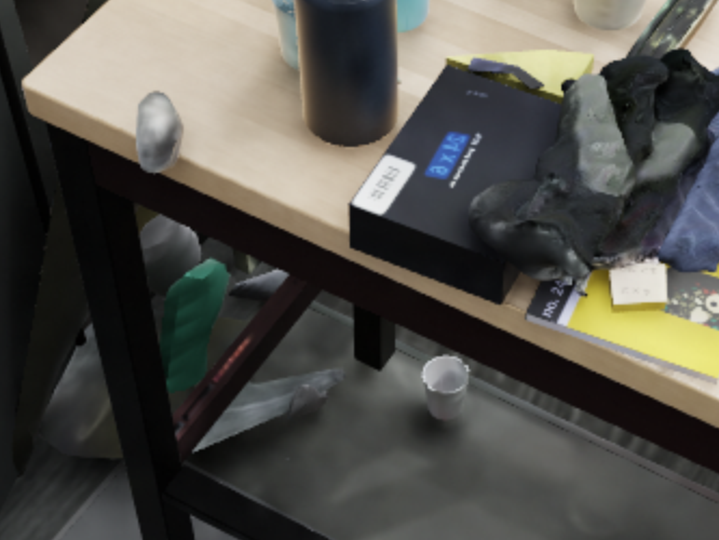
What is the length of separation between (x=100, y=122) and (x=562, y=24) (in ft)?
1.467

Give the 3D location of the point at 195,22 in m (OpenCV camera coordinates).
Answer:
(-0.156, -0.236, 1.555)

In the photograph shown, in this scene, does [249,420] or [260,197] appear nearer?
[260,197]

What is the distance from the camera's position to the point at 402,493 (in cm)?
241.1

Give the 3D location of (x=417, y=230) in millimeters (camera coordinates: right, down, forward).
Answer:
(47, -32, 1308)

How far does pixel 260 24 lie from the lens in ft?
5.092

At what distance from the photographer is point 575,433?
247.1 centimetres

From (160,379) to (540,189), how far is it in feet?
2.367

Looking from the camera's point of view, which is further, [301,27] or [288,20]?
[288,20]

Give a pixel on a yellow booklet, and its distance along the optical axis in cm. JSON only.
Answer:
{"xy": [687, 338], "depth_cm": 129.0}

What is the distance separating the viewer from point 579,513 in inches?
93.63

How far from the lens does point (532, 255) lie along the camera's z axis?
1262 millimetres

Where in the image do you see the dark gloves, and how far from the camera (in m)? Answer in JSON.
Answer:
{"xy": [657, 111], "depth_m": 1.394}

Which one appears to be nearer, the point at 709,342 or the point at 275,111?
the point at 709,342

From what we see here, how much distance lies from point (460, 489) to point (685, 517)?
33.8cm

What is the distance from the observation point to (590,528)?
2.361 meters

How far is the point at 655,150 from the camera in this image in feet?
4.442

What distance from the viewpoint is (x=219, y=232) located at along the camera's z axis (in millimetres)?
1516

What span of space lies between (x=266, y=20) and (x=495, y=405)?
1.099 metres
